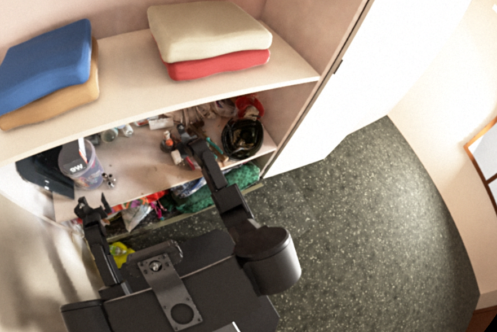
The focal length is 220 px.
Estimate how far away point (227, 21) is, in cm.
58.6
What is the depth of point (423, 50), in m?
1.12
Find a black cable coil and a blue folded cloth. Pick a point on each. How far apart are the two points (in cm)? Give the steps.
Black cable coil: pixel (230, 142), depth ≈ 102.5 cm
Blue folded cloth: pixel (49, 64), depth ≈ 36.2 cm
Offset in the image plane ≈ 46.6 cm
Depth offset = 102.5 - 36.2 = 66.3 cm
Total distance = √(offset in the image plane² + depth offset²) = √(46.6² + 66.3²) = 81.0 cm
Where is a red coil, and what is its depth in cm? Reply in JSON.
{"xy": [256, 103], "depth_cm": 104.3}
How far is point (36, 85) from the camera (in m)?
0.34
